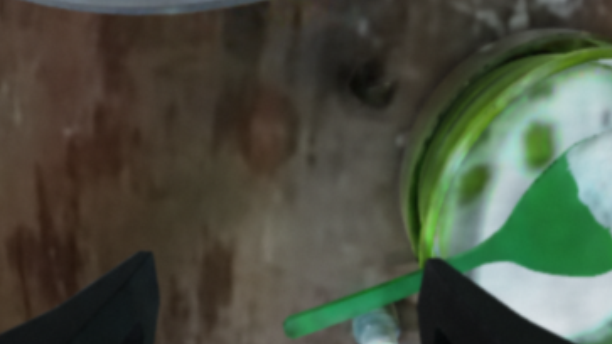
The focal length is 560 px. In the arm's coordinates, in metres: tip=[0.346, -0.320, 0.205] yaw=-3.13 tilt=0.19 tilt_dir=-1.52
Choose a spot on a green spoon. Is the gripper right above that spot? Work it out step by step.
Green spoon: at (558, 220)
Spot straight below the gripper: (293, 105)
Error right in the image ≈ 0.122 m
Error up in the image ≈ -0.039 m
Image right, in the arm's axes = (cos(yaw), sin(yaw)) = (cos(-3.13), sin(-3.13)) = (-1.000, -0.012)
Image up, in the arm's axes = (-sin(yaw), cos(yaw)) = (0.012, -1.000)
Move = error right · image right + error up · image up = 0.122 · (-1.000, -0.012) + (-0.039) · (0.012, -1.000) = (-0.122, 0.038) m
New position = tip + move = (0.346, -0.320) + (-0.122, 0.038) = (0.224, -0.282) m
Length of the move = √((-0.122)² + 0.038²) = 0.128 m
Lined up (within 0.02 m)? 0.128 ≥ 0.02, so no
